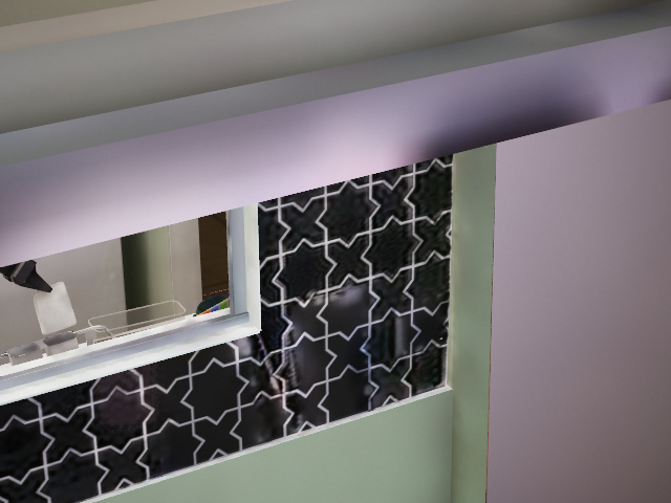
Question: In this picture, how far from the camera is the pale sponge @ (56, 305), in cm? Reply in plain English.
Answer: The depth of the pale sponge @ (56, 305) is 374 centimeters.

Question: How far into the scene is point (254, 484), counting from the camera, in cm? Reply in plain English.
Answer: Point (254, 484) sits 361 centimeters from the camera.

Question: Camera-to-point (536, 288) range, in cm? Reply in plain English.
Answer: The camera sees point (536, 288) at a depth of 365 centimeters.

Question: What's the depth of point (310, 491) in this frame, in cm? Reply in plain English.
Answer: By my estimate, point (310, 491) is 370 centimeters from the camera.

Question: Depth to point (643, 395), please. Use cm. Reply in plain English.
Answer: The z-distance from the camera to point (643, 395) is 395 centimeters.

Question: Depth estimate for point (659, 357), please. Use cm. Reply in plain English.
Answer: By my estimate, point (659, 357) is 393 centimeters from the camera.

Question: Quick one: depth of point (635, 178), in cm? Reply in plain English.
Answer: The estimated depth of point (635, 178) from the camera is 369 centimeters.

Question: how far point (536, 288) from the pale sponge @ (56, 305)
Use cm. Reply in plain English.
Answer: Measured point to point, point (536, 288) and the pale sponge @ (56, 305) are 105 centimeters apart.

